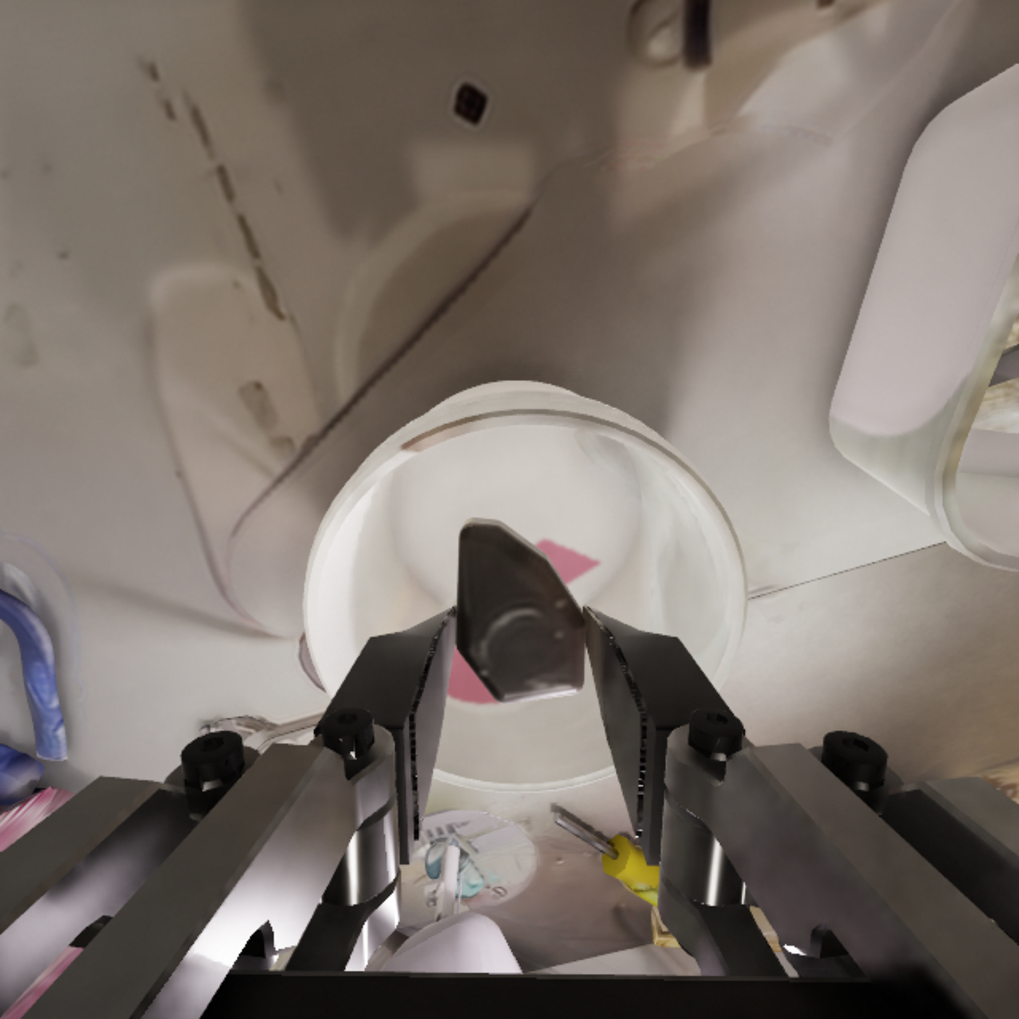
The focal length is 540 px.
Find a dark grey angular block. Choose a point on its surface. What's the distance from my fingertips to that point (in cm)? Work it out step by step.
Where the fingertips would meet: pixel (519, 615), depth ≈ 12.7 cm
Dark grey angular block: pixel (543, 639), depth ≈ 11.7 cm
Forward = object depth − fingertip depth = 11.7 − 12.7 = -1.0 cm
Right of the fingertips ≈ 0.5 cm
Down from the fingertips ≈ 0.3 cm
Total distance = √(forward² + right² + down²) = √((-1.0)² + 0.5² + 0.3²) = 1.2 cm
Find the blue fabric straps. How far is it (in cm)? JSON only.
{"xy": [37, 679], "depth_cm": 19.6}
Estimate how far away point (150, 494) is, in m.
0.18
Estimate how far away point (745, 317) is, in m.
0.16
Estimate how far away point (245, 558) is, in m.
0.19
